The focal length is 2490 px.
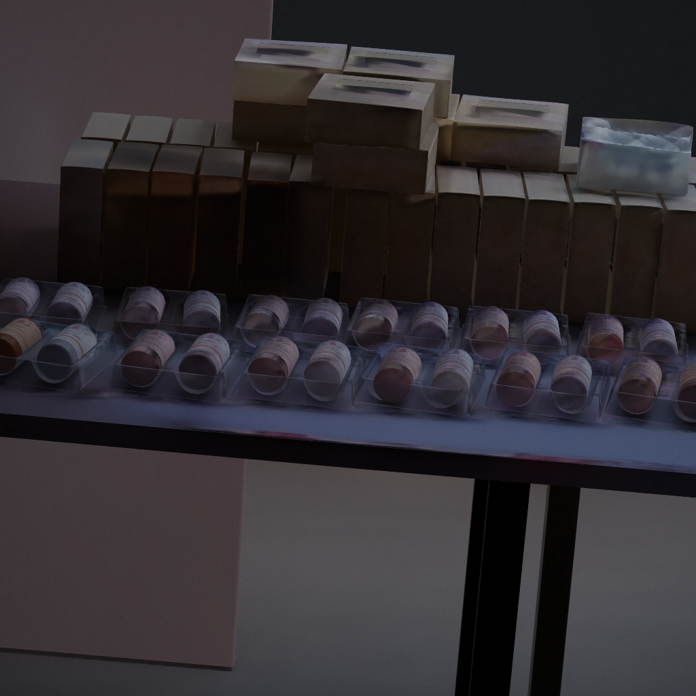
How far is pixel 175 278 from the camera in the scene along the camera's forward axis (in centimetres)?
202.1

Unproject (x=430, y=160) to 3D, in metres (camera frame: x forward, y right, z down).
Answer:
(2.011, 0.067, -0.151)

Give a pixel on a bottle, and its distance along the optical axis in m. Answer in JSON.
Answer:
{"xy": [201, 313], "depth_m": 1.894}

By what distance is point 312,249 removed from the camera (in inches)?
79.21

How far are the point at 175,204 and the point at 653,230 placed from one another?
385mm

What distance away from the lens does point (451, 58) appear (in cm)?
215.4

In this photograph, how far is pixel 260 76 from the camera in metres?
2.09

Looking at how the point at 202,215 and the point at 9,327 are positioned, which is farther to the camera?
the point at 202,215

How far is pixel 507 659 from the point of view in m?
1.87

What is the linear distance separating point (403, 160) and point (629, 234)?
194 millimetres

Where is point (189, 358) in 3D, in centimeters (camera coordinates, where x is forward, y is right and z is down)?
(179.4, -11.4, 0.8)

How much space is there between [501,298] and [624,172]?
145 mm

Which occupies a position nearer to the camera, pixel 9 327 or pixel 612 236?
pixel 9 327

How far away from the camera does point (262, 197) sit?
6.559 ft

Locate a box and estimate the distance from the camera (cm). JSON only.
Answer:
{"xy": [276, 125], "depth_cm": 210.1}

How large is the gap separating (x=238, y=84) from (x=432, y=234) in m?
0.21

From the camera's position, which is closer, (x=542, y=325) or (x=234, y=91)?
(x=542, y=325)

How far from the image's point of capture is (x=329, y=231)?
2.05 metres

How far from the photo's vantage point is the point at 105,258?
2.02 metres
